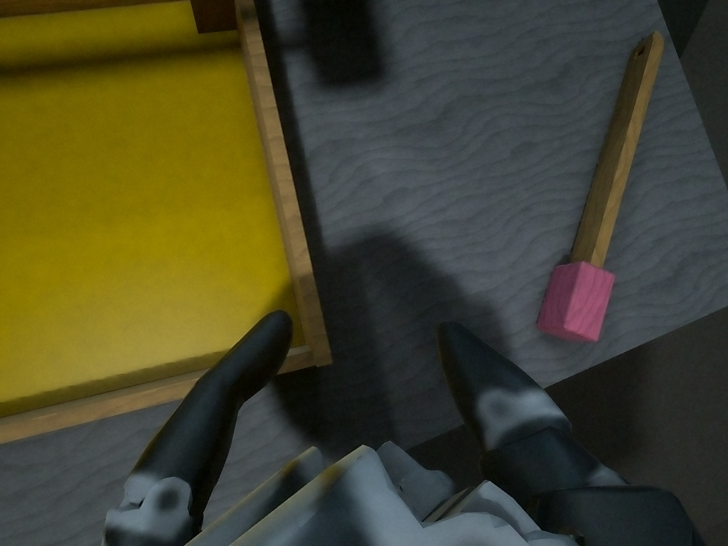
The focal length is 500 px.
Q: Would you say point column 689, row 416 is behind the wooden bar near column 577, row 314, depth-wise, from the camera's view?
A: yep
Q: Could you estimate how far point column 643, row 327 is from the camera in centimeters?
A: Somewhere near 23.3 centimeters.
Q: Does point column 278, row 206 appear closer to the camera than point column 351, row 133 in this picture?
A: yep
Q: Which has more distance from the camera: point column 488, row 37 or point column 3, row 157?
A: Point column 488, row 37, it's more distant.
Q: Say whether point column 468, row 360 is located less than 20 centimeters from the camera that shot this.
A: yep
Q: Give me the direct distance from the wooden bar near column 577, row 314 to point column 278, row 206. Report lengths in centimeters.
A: I'd say 12.5 centimeters.
